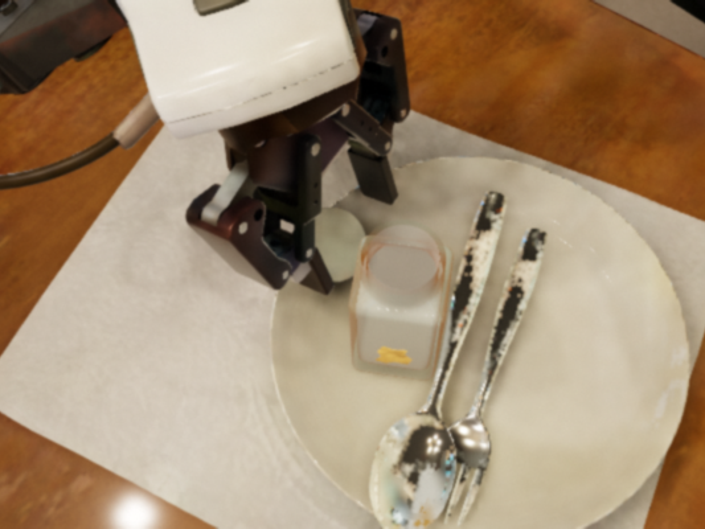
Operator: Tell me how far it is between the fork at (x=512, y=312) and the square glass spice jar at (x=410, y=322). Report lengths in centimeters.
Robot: 9.9 centimetres.
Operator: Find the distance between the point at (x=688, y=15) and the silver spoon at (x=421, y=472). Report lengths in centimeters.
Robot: 145.9 centimetres.
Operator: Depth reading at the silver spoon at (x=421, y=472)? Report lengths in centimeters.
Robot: 41.2 centimetres.
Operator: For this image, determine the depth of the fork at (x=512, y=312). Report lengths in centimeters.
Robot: 44.7 centimetres.
